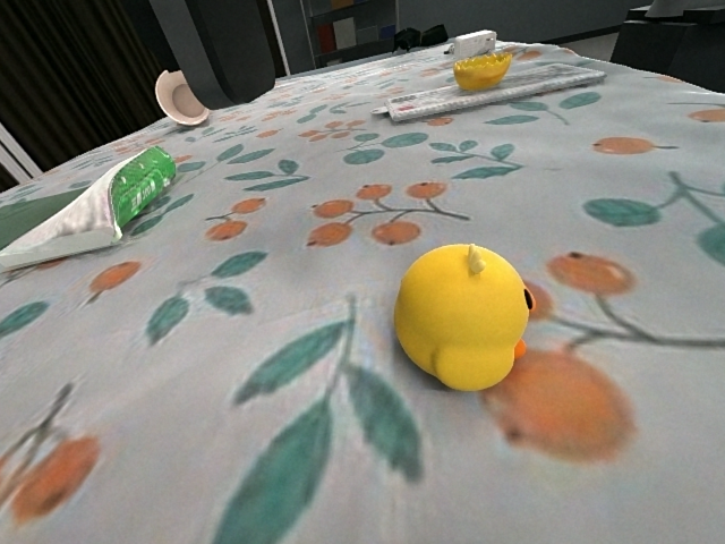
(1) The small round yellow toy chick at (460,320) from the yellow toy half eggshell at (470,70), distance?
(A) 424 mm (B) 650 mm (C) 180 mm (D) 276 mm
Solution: (D)
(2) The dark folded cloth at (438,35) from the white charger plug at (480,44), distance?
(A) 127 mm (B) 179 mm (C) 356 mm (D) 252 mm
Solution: (C)
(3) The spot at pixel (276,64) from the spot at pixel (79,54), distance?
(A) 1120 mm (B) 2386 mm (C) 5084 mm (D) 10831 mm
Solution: (A)
